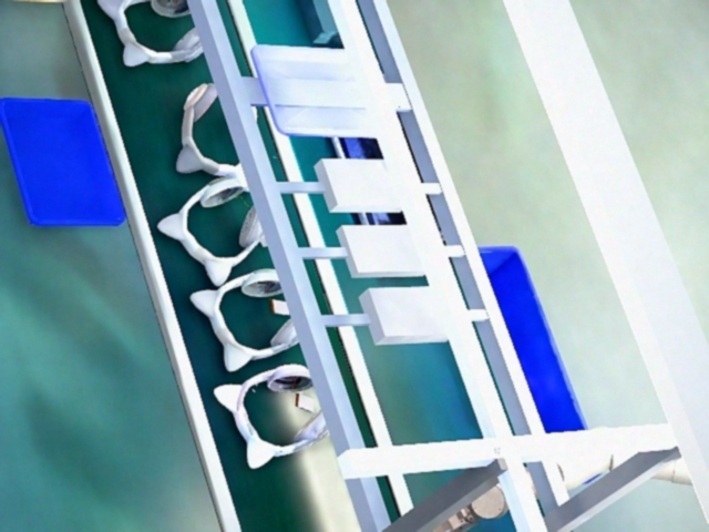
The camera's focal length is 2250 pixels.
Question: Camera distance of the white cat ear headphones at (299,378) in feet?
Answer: 14.8

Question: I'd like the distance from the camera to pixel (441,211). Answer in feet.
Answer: 14.5

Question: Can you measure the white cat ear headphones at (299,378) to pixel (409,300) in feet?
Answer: 1.3

